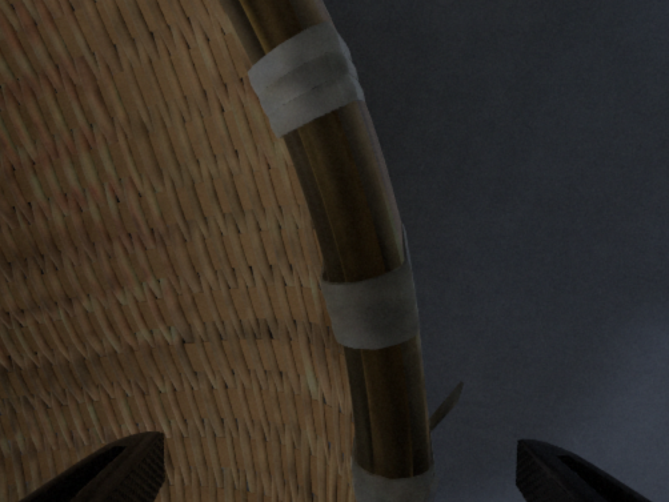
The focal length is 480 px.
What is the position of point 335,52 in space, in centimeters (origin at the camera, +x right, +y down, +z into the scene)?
(0.0, -2.1, 5.0)

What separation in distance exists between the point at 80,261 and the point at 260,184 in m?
0.071

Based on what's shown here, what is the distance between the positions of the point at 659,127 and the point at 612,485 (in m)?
0.086

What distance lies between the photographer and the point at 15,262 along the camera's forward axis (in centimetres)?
16.1

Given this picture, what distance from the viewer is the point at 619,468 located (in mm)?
156

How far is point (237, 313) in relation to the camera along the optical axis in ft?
0.474

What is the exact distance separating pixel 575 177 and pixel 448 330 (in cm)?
5.8

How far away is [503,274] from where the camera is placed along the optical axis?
140 mm

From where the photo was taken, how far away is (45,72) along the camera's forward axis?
133mm

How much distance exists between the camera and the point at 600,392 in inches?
5.80

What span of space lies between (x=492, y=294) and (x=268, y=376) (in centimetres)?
7.1

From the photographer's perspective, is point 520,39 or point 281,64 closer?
point 281,64

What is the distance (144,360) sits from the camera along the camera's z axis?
0.162 meters

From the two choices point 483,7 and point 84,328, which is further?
point 84,328

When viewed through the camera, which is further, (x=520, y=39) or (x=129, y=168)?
(x=129, y=168)

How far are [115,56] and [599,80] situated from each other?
123mm

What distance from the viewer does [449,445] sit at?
167mm

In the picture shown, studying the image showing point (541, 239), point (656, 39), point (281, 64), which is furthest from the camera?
point (541, 239)

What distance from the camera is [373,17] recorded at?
0.121 m

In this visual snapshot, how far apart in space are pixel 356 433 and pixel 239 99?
8.3cm

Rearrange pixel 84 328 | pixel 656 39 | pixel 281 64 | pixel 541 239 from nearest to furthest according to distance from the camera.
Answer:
1. pixel 281 64
2. pixel 656 39
3. pixel 541 239
4. pixel 84 328

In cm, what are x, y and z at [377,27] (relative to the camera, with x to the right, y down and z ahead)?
(1.1, -5.8, 12.2)

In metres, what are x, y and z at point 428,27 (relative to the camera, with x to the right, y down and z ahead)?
(0.024, -0.056, 0.119)
